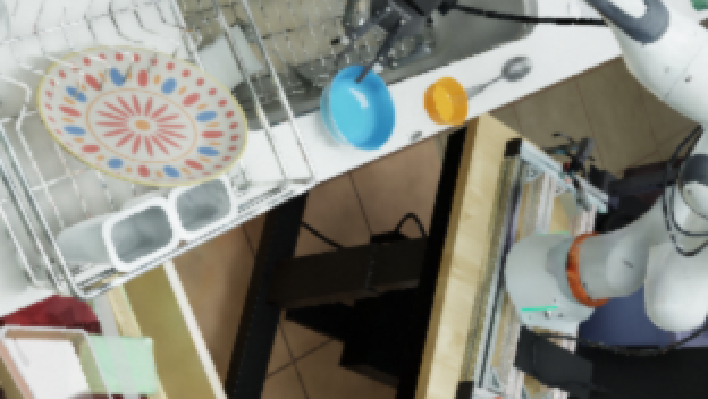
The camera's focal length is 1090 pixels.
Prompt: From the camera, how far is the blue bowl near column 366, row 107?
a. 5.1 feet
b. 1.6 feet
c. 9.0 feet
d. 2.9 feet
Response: a.

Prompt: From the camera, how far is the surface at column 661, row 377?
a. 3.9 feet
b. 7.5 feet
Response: b.

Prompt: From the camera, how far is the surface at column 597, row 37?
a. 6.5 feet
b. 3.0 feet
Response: a.

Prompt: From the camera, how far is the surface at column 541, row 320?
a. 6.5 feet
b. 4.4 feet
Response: a.

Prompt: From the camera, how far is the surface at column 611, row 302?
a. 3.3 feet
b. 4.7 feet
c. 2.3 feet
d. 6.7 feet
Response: d.

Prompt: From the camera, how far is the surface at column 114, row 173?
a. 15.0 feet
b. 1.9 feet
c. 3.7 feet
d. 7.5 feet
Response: c.

